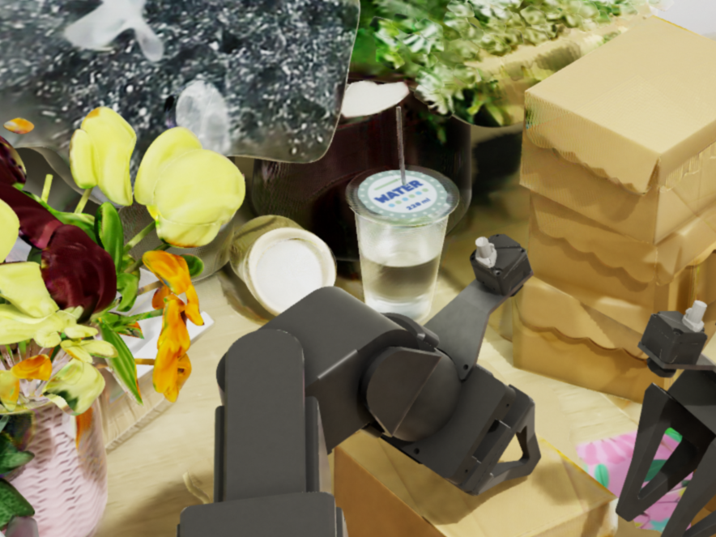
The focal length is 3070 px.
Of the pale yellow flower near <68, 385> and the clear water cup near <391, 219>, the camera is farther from the clear water cup.
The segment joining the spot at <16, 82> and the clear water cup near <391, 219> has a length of 0.28 metres.
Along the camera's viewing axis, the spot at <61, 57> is 1.98 metres out.
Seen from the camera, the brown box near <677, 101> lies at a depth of 1.98 metres.
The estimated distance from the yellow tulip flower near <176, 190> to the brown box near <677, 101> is 0.36 metres.
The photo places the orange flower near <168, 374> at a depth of 1.81 metres.
